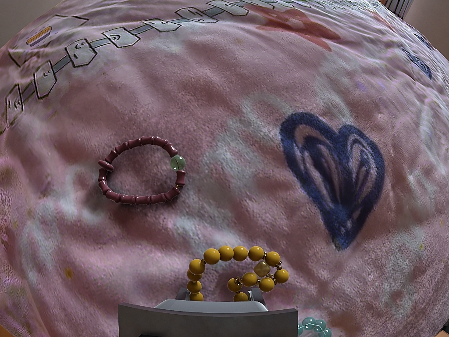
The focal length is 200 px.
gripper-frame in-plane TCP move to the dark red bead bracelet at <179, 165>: left by 1.1 inches and up by 3.1 inches
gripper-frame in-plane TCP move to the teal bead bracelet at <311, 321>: right by 2.6 inches and down by 1.4 inches
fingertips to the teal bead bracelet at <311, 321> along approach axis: 0.3 inches
